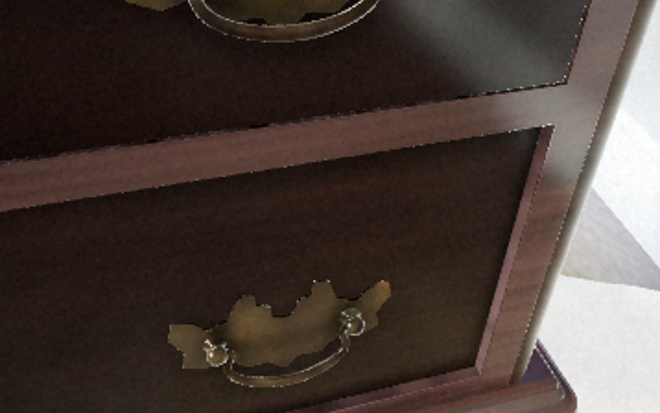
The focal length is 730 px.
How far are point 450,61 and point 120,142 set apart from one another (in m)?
0.11

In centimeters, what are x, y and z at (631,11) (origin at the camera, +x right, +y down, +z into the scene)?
(10.7, -6.9, 26.0)

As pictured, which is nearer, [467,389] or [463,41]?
[463,41]

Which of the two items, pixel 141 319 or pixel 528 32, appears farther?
pixel 141 319

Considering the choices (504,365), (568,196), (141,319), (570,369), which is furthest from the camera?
(570,369)

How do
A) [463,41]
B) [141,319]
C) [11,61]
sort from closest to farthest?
[11,61] → [463,41] → [141,319]

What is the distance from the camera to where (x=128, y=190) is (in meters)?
0.24

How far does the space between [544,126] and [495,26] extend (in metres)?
0.06

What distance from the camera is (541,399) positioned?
0.41 m

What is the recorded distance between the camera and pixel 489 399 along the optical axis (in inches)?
15.85

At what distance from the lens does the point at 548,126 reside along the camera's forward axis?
0.950 ft

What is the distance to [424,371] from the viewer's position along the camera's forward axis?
384 millimetres

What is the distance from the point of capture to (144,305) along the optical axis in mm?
289

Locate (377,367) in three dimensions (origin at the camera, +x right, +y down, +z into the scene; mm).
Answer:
(24, 81, 368)

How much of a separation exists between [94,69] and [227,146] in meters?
0.05

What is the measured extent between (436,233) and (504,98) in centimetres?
7.1

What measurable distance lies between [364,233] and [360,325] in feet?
0.16

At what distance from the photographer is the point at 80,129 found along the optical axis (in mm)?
225

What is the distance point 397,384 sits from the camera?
38.4cm

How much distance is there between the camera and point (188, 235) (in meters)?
0.27

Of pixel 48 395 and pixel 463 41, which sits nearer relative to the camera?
pixel 463 41

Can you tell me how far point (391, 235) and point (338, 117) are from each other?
2.92 inches

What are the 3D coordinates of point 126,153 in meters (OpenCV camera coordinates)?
(-0.065, -0.017, 0.234)
